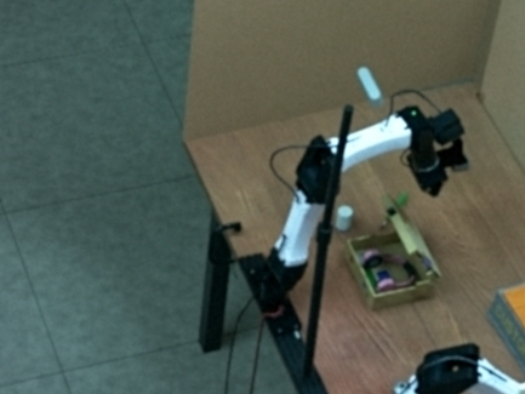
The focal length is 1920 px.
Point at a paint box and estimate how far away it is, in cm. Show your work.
Pixel: (399, 239)
Endpoints: (354, 275), (421, 239)
Apparent size = √((421 - 354)² + (275 - 239)²) = 76 px
Real size ≈ 18.1 cm
Depth = focal length · real size / apparent size = 1920 · 18.1 / 76 = 457.3 cm
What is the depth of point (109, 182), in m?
5.64
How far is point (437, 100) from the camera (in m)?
4.99
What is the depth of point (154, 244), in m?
5.49
